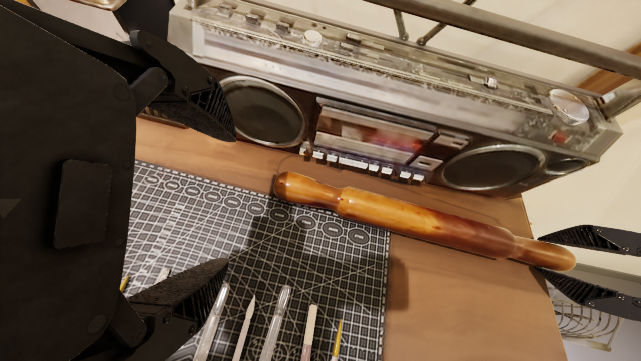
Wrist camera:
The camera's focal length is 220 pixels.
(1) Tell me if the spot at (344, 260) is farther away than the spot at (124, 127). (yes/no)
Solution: Yes.
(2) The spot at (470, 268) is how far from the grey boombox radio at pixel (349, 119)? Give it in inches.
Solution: ~10.0 in
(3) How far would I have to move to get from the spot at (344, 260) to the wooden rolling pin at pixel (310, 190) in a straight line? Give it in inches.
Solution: I'd say 3.8 in.
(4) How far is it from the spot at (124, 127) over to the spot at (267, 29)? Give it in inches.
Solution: approx 7.2 in
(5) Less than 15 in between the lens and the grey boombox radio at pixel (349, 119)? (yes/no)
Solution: Yes.
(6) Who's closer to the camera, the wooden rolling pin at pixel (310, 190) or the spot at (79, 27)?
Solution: The spot at (79, 27) is nearer the lens.
